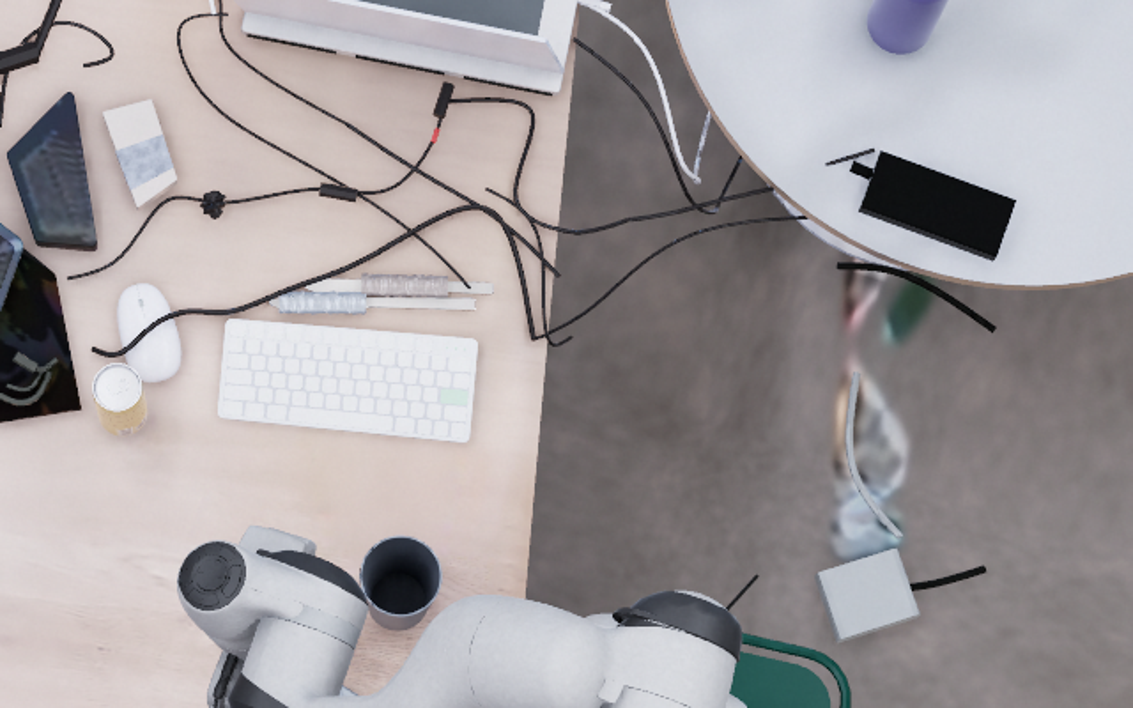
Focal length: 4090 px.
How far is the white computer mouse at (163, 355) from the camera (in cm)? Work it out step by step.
True span ≈ 5.1 cm
Opposite edges: (146, 336), (176, 371)
Span in the image = √((176 − 146)² + (371 − 336)²) = 46 px
Depth = focal length × true span ÷ span in the image = 4090 × 5.1 ÷ 46 = 453.5 cm
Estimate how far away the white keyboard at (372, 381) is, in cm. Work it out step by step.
True span ≈ 27.7 cm
Opposite edges: (221, 368), (474, 391)
Span in the image = √((474 − 221)² + (391 − 368)²) = 254 px
Depth = focal length × true span ÷ span in the image = 4090 × 27.7 ÷ 254 = 446.0 cm
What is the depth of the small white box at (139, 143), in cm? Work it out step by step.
True span ≈ 10.9 cm
Opposite edges: (127, 106), (157, 196)
Span in the image = √((157 − 127)² + (196 − 106)²) = 95 px
Depth = focal length × true span ÷ span in the image = 4090 × 10.9 ÷ 95 = 469.3 cm
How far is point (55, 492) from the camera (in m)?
4.431
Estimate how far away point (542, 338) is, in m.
4.501
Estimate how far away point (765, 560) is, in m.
5.215
